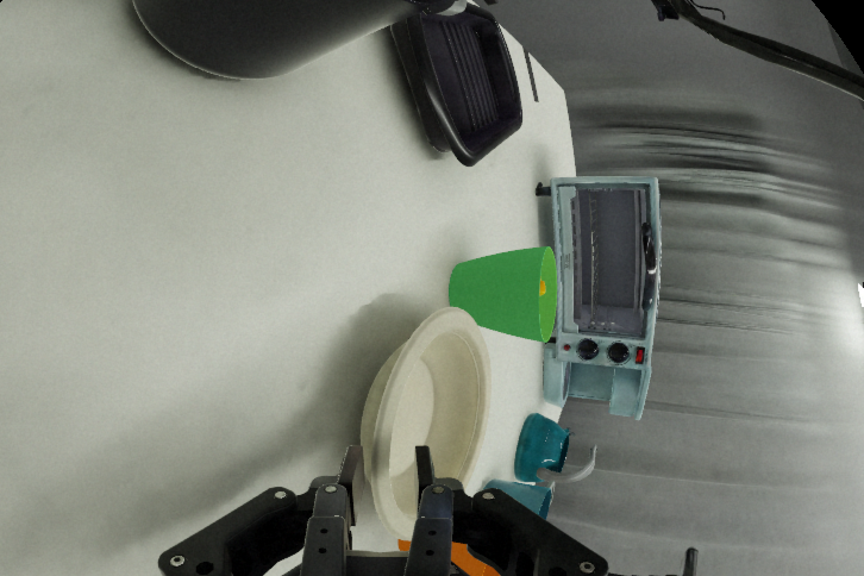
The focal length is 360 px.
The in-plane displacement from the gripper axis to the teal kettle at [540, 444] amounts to 22.2cm right and 16.9cm down.
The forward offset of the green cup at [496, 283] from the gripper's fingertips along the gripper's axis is 11.0cm.
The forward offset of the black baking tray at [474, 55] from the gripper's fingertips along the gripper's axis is 20.3cm.
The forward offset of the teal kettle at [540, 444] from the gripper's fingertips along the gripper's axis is 34.1cm.
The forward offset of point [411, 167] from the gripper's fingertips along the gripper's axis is 9.7cm.
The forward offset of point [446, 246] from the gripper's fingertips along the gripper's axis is 14.2cm.
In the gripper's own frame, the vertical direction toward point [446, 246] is up.
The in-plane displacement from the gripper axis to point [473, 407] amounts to 6.3cm right and 1.7cm down.
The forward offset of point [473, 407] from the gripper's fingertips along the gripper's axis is 12.0cm.
